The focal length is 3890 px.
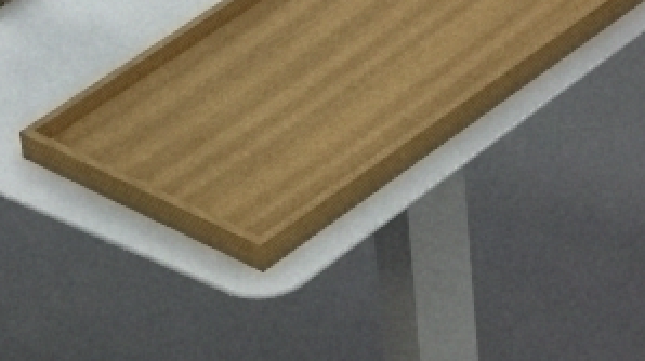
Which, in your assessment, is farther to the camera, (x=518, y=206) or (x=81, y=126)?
(x=518, y=206)

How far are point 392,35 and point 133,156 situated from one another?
25.5 cm

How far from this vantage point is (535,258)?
4.25 m

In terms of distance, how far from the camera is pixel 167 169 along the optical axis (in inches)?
119.10

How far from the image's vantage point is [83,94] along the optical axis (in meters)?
3.09

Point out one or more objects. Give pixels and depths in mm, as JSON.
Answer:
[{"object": "wooden tray wall", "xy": [529, 61], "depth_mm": 3088}]

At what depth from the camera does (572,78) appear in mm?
3098

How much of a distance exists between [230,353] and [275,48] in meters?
1.04

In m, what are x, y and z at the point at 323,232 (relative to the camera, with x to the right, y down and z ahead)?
(0.001, 0.039, 2.953)

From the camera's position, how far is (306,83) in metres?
3.11

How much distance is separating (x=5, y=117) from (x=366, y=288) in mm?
1166

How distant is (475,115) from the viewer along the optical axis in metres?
3.06

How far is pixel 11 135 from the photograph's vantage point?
309.7 cm

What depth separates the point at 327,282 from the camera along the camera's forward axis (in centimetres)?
424.7

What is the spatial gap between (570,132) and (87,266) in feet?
1.92

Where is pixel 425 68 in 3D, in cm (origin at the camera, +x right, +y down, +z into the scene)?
(8.2, -9.0, 311.3)
